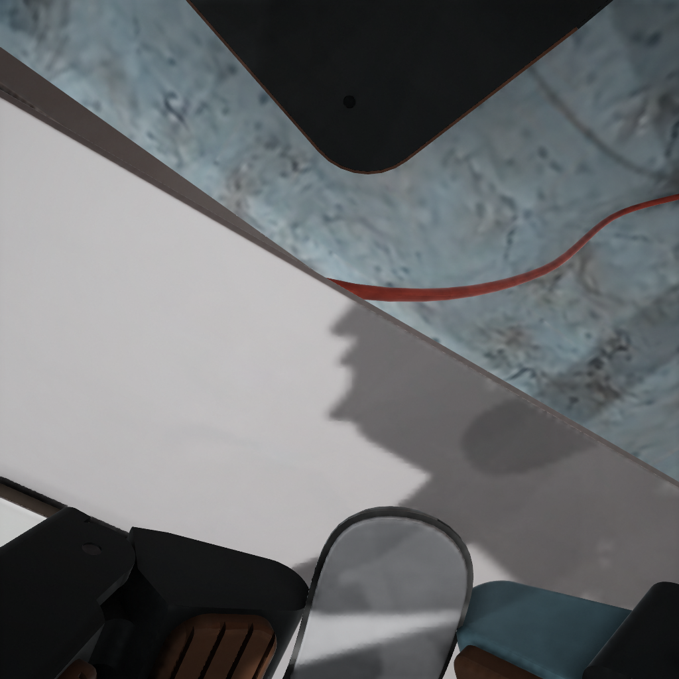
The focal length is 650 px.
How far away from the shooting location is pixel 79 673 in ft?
0.21

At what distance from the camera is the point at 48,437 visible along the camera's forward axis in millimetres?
170

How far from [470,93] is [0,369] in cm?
57.7

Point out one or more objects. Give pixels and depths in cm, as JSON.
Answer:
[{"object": "dark red hose", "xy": [362, 292], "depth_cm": 35.0}, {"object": "curved flat strip", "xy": [382, 583], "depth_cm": 8.6}]

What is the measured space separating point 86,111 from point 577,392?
3.569ft

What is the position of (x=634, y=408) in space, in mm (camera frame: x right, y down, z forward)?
(514, 121, 1130)

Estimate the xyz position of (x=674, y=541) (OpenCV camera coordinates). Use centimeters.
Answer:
(8.1, 4.9, 15.7)

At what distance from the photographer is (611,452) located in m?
0.15

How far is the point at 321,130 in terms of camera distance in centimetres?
67.6

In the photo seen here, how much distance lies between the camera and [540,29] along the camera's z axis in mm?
597

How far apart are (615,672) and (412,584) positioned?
0.086ft

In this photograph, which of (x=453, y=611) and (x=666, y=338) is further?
(x=666, y=338)

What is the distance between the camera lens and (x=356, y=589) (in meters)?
0.09

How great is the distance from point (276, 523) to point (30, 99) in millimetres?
122

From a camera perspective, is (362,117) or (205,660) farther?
(362,117)

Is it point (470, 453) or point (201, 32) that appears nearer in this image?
point (470, 453)

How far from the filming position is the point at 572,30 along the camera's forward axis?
0.59 m

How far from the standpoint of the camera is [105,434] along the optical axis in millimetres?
166
